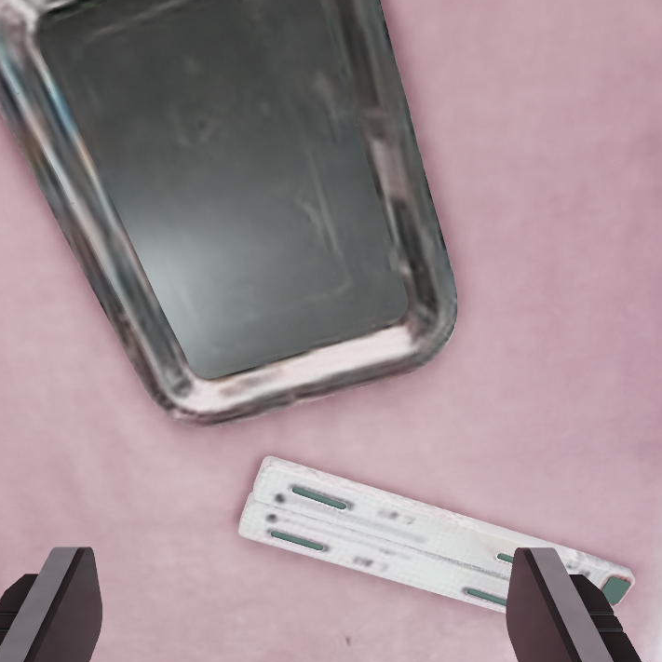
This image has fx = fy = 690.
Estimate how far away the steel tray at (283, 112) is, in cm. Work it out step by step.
True size ≈ 18.9 cm
Edges: (45, 199), (407, 104)
Size in the image = √((407 - 45)² + (199 - 104)²) = 374 px
Distance = focal length × true size / size in the image = 690 × 18.9 / 374 = 34.9 cm
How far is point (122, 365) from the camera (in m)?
0.422
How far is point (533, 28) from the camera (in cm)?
33.3
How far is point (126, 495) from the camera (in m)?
0.467
